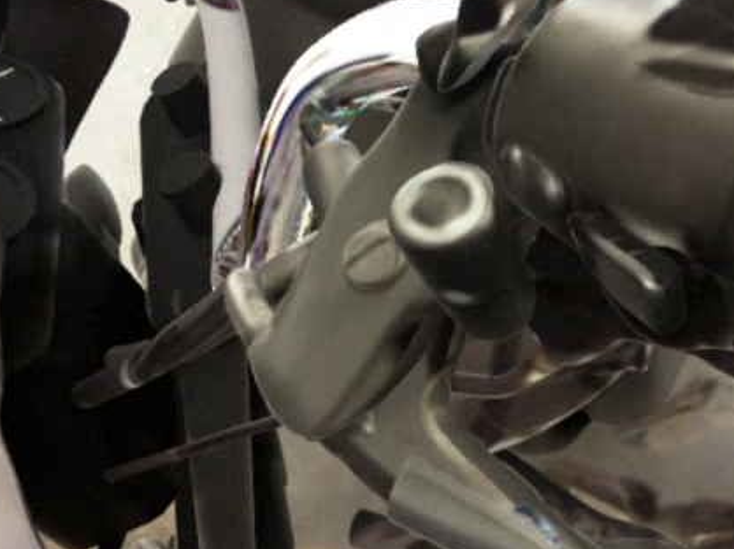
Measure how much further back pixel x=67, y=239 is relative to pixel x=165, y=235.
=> 77mm
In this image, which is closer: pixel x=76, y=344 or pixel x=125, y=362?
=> Pixel x=125, y=362
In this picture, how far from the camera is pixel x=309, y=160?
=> 211mm
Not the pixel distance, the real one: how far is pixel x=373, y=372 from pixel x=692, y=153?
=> 72mm
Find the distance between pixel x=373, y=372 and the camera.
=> 171mm
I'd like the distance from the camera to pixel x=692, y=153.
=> 136mm
